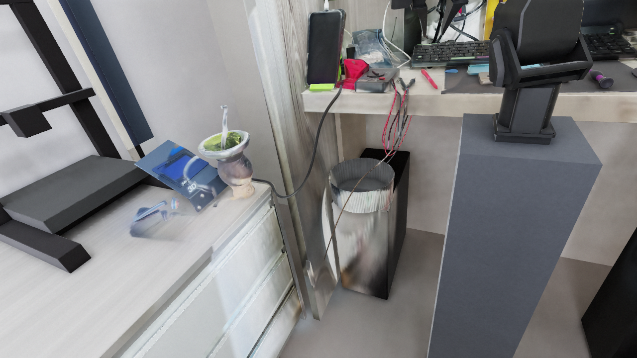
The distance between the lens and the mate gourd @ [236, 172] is 61.9 cm.
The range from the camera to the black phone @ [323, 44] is 66.2 cm.
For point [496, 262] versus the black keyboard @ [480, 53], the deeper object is the black keyboard @ [480, 53].
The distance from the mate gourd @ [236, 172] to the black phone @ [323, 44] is 35.4 cm.
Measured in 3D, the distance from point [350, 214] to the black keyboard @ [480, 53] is 53.2 cm.
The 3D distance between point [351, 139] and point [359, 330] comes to 64.4 cm.
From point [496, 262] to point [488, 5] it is 68.9 cm.
